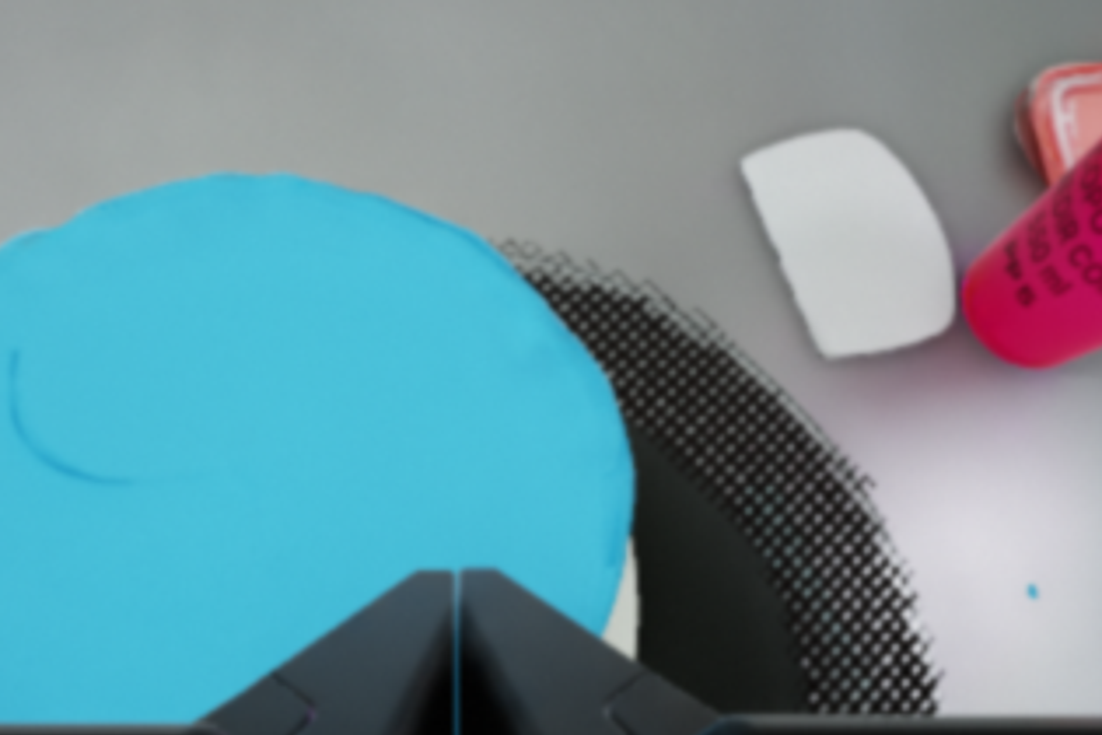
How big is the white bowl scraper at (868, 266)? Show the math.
Real size ≈ 10.9 cm
Endpoints: (812, 133), (902, 346)
Apparent size = √((902 - 812)² + (346 - 133)²) = 231 px
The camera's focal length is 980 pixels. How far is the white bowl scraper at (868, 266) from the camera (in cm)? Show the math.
Distance = focal length × real size / apparent size = 980 × 10.9 / 231 = 46.2 cm
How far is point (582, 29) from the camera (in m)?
0.47
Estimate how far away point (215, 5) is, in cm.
44.3
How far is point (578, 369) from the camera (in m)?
0.19
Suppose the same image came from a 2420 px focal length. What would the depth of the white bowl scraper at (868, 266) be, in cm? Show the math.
Distance = focal length × real size / apparent size = 2420 × 10.9 / 231 = 114.2 cm
